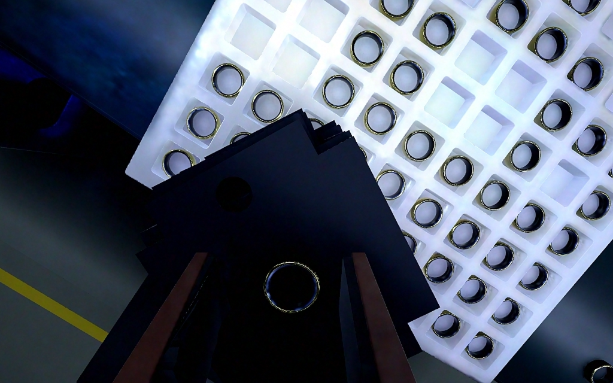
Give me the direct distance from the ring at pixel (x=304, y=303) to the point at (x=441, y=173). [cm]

15.3 cm

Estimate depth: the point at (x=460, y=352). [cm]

23.1 cm

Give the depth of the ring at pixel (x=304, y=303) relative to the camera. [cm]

11.8 cm

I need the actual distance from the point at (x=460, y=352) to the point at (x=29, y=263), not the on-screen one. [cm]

141.7 cm

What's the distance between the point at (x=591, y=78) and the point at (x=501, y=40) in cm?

8.1 cm

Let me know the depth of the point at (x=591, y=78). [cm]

20.8 cm

